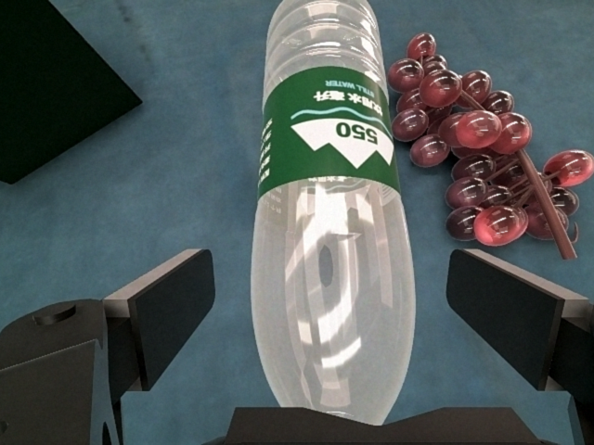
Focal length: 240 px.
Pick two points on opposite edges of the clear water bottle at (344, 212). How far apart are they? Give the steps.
True size ≈ 5.4 cm
Edges: (256, 212), (404, 212)
Size in pixels = 404 - 256 = 148 px
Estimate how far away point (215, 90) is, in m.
0.174
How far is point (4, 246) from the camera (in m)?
0.137
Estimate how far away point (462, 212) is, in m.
0.129
